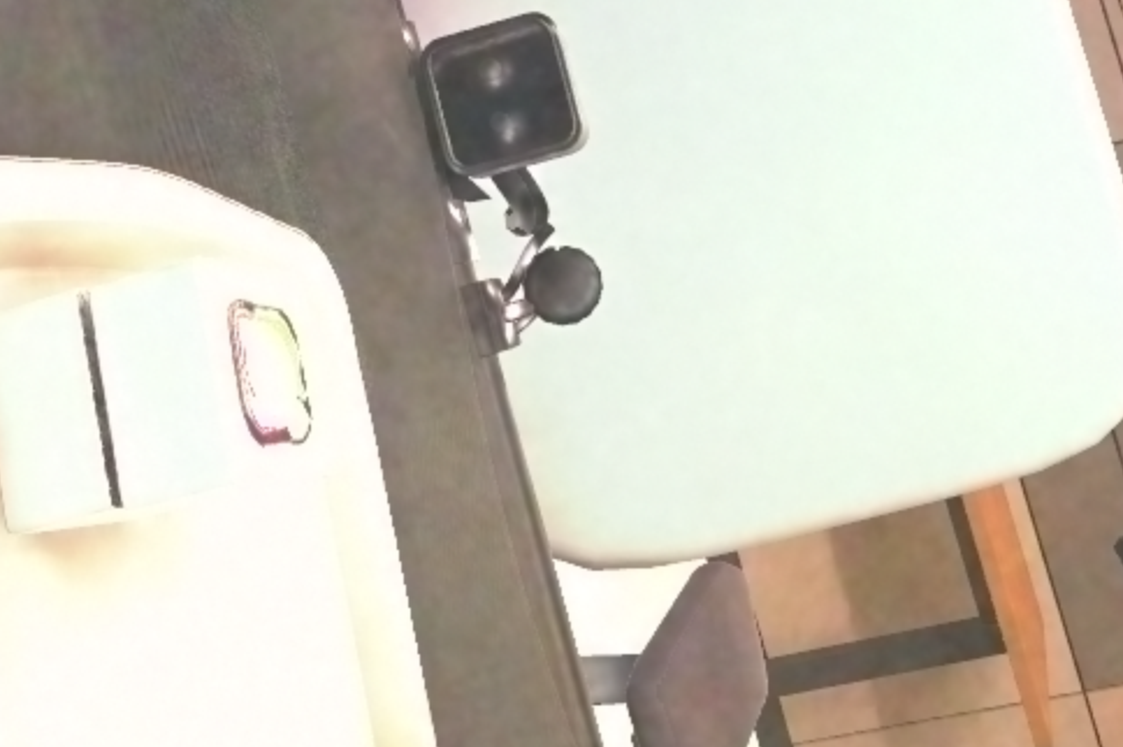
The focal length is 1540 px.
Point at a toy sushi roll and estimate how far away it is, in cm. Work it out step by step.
Pixel: (216, 349)
Opposite edges: (188, 260), (232, 501)
Size in pixels = sqrt((232 - 188)^2 + (501 - 260)^2) = 245 px
True size ≈ 4.2 cm
Depth = focal length * true size / size in pixels = 1540 * 4.2 / 245 = 26.4 cm
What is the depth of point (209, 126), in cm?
36.2
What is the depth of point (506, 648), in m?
0.44
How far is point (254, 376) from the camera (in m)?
0.25
